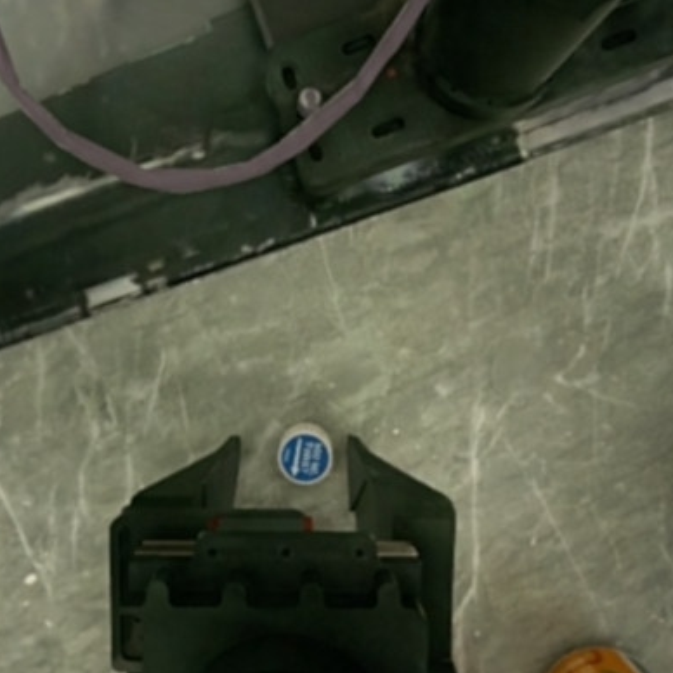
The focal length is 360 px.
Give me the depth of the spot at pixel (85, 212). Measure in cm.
About 18.5 centimeters

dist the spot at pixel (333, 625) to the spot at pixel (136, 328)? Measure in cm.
About 17.3 centimeters

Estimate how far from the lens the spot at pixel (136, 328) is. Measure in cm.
About 19.1 centimeters

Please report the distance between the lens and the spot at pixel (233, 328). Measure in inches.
About 7.7 inches

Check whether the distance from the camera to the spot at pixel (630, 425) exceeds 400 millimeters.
No

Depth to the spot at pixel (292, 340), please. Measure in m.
About 0.199 meters

